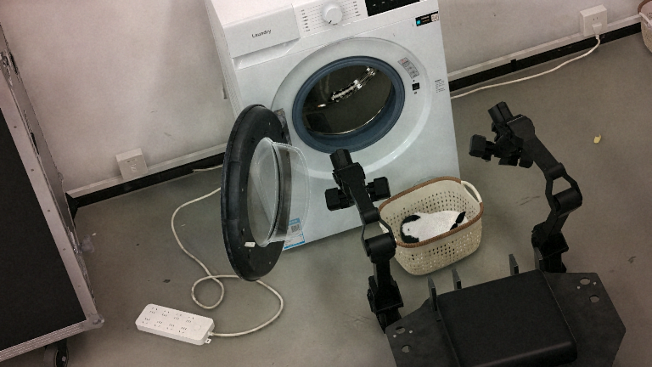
From the viewpoint of this photo, the white basket near [402, 249] is 3.9 m away.
From the viewpoint of this photo, the spot at pixel [528, 276] is 3.6 m away.
From the viewpoint of this photo, the spot at pixel [244, 253] is 3.5 m away.
From the viewpoint of this photo, the spot at pixel [476, 288] is 3.6 m away.
From the viewpoint of this photo, the spot at pixel [401, 65] is 3.8 m away.
From the viewpoint of this photo, the spot at pixel [413, 332] is 3.6 m away.
